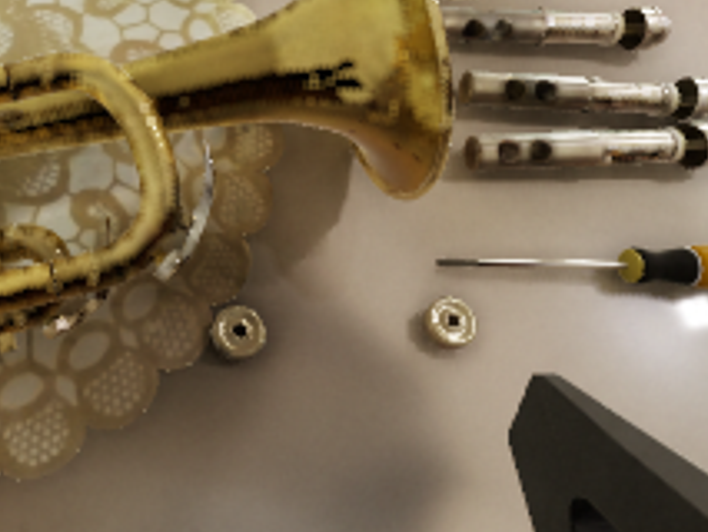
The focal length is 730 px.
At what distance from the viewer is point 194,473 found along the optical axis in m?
0.28

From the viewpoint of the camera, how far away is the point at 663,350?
0.36 meters

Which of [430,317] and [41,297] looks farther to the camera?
[430,317]

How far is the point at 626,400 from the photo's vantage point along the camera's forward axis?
0.35 meters

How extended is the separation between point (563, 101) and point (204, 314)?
0.20m

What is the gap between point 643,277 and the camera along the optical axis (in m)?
0.36

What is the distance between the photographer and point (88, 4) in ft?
1.10

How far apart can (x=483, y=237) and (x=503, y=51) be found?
112 mm

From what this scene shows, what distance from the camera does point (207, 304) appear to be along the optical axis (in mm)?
303

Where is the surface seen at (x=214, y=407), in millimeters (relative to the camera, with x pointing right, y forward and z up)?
(-58, 290, -54)

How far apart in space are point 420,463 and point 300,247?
0.10 metres

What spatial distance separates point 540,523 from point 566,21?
34.0 cm

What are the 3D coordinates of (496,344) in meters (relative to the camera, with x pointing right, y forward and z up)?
(0.051, 0.340, -0.029)

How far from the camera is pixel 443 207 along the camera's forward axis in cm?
35.8

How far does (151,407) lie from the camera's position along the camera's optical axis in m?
0.28

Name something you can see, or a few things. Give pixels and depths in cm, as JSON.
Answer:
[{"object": "silver valve piston", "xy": [593, 94], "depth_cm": 38.9}]
